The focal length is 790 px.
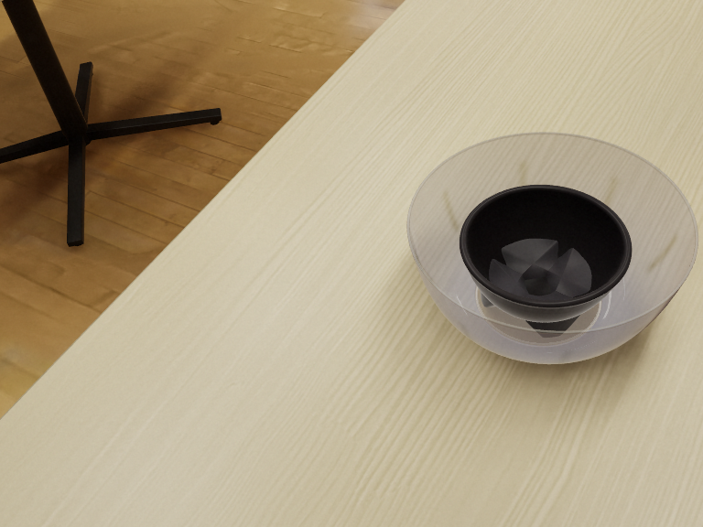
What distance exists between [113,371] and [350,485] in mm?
223

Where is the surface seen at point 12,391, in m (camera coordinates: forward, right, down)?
(1.507, -0.665, 0.250)

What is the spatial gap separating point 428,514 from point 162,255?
0.34 meters

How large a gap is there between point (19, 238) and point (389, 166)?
1.32 metres

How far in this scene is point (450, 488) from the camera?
54.4cm

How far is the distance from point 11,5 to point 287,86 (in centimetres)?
71.8

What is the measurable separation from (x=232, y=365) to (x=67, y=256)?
1248 millimetres

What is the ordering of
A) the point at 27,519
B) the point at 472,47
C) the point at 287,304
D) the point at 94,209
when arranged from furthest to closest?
the point at 94,209 → the point at 472,47 → the point at 287,304 → the point at 27,519

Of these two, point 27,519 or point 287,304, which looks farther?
point 287,304

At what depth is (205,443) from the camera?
0.58 metres

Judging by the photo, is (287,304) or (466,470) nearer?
(466,470)

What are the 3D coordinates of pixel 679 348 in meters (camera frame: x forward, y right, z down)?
(0.602, 0.244, 0.063)

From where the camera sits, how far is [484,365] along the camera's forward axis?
1.991ft

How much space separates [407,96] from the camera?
2.752 ft

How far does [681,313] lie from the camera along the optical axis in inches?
24.50

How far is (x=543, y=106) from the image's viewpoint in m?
0.81

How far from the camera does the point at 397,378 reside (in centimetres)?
60.6

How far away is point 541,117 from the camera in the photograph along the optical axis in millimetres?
794

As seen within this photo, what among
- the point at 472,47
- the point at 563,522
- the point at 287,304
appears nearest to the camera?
the point at 563,522

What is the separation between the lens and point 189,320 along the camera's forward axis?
66.4 centimetres

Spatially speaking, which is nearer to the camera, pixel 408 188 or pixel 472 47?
pixel 408 188

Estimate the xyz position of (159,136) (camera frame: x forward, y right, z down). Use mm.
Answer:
(2009, -496, -328)

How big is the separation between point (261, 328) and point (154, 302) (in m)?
0.10
